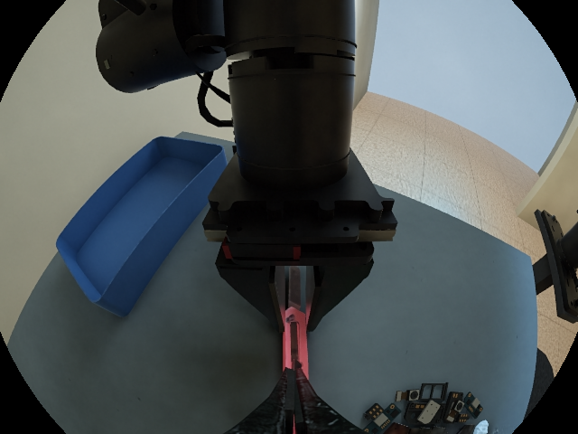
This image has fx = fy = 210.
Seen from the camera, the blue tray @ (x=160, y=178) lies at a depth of 24.3 cm.
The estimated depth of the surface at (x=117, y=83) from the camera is 7.4 cm.
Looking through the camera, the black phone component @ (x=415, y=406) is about 9.2 cm away.
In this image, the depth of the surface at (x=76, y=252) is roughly 16.5 cm.
